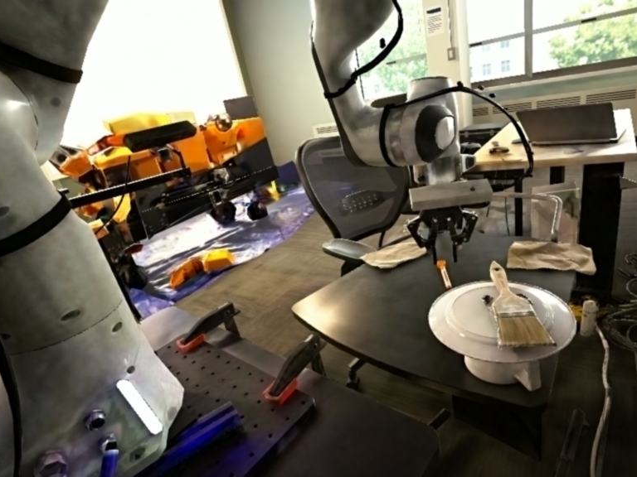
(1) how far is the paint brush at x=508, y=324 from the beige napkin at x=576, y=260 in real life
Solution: Around 0.396 metres.
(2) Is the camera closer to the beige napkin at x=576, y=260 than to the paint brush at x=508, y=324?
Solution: No.
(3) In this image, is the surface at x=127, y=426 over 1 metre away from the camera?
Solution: No.
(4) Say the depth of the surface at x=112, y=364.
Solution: Around 0.383 metres.
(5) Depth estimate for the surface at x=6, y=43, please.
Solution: Around 0.332 metres.
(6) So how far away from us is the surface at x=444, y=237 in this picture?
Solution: Around 0.971 metres.
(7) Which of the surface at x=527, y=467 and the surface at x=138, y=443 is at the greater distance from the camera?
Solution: The surface at x=527, y=467.
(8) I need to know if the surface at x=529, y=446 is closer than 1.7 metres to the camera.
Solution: Yes.
